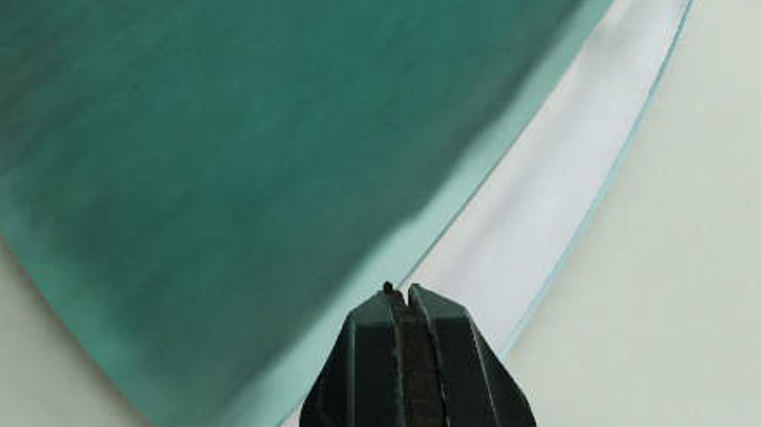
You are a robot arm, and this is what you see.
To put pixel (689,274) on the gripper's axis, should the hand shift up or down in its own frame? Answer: It's down in the gripper's frame.
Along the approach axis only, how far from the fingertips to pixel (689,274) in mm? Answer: 47 millimeters or so.
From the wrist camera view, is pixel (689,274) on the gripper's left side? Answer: No
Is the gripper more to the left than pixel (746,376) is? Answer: Yes
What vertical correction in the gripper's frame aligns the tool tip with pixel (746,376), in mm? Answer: It's 61 millimeters down in the gripper's frame.
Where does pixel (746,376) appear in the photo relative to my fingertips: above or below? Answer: In the photo, pixel (746,376) is below the fingertips.
